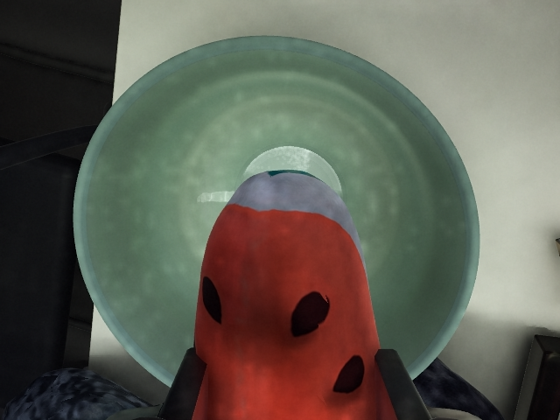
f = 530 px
the depth at the watermelon slice at column 279, row 342? In cm, please. Reply in plain English. Answer: In camera coordinates, the watermelon slice at column 279, row 342 has a depth of 11.4 centimetres.
the depth at point column 290, row 342? In cm, please. Reply in plain English. Answer: In camera coordinates, point column 290, row 342 has a depth of 11.4 centimetres.
the depth at point column 3, row 98? In cm, please. Reply in plain English. Answer: In camera coordinates, point column 3, row 98 has a depth of 113.6 centimetres.
the depth at point column 115, row 293? In cm, please. Reply in plain English. Answer: In camera coordinates, point column 115, row 293 has a depth of 24.3 centimetres.
the depth at point column 64, row 201? In cm, please. Reply in plain English. Answer: In camera coordinates, point column 64, row 201 has a depth of 75.6 centimetres.
